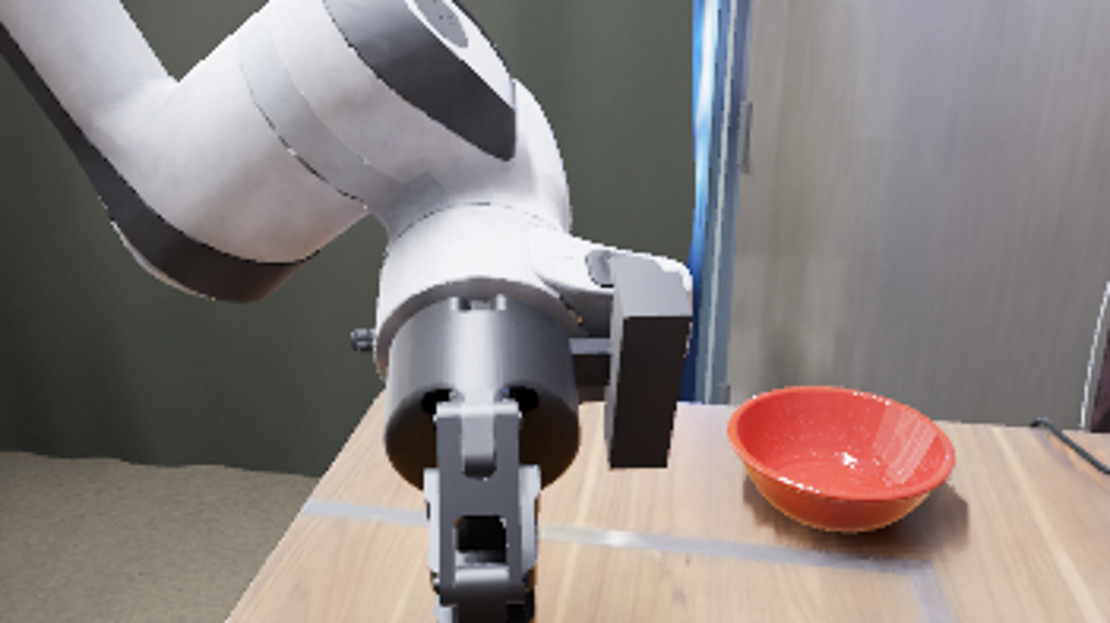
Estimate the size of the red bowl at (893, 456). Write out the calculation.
Physical size ~ 15.6 cm
Edge pixels: (740, 458), (955, 458)
Size in the image = 955 - 740 = 215 px
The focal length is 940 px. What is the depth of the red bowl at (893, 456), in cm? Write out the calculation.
Depth = focal length * physical size / size in the image = 940 * 15.6 / 215 = 68.2 cm
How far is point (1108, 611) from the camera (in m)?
0.62
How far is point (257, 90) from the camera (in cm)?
37.4
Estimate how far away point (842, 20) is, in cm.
181.2
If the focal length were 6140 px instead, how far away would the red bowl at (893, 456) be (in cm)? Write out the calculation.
Depth = focal length * physical size / size in the image = 6140 * 15.6 / 215 = 445.5 cm
